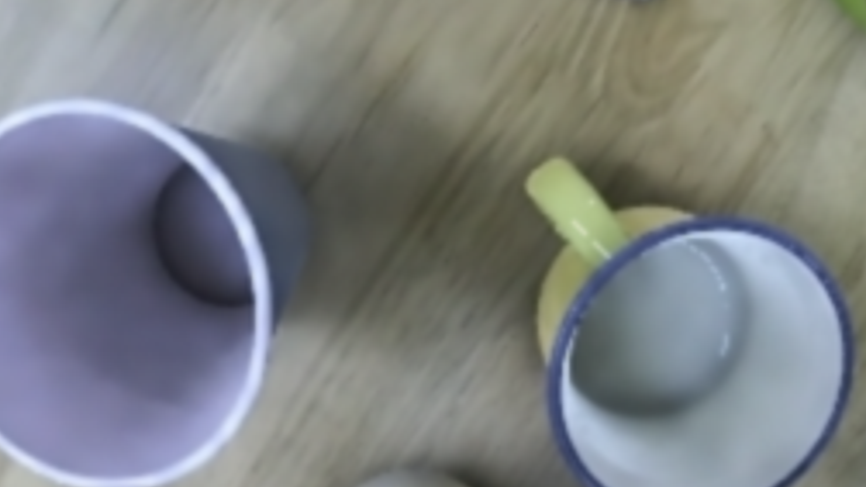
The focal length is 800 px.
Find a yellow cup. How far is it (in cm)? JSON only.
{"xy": [743, 340], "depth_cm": 29.6}
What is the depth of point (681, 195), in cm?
30.1
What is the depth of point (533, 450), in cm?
31.7
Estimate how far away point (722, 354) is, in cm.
30.2
